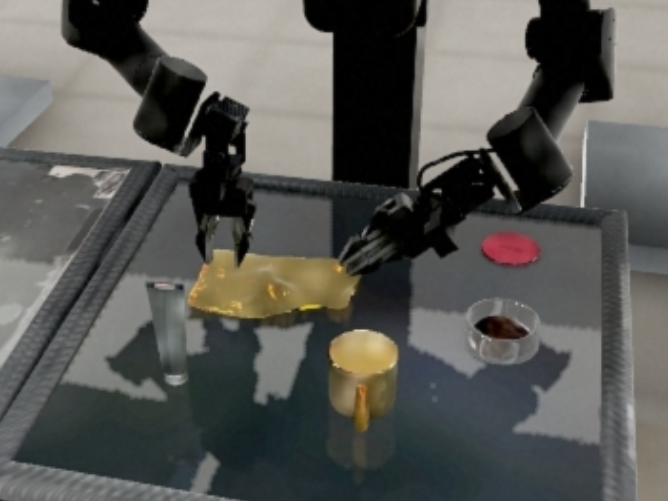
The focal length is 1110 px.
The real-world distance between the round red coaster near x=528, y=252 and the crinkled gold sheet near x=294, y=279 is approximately 0.38 m.
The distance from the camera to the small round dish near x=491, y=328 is 1.62 m.
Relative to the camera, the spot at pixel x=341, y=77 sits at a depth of 2.01 m.
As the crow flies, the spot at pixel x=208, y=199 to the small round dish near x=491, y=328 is 0.45 m.
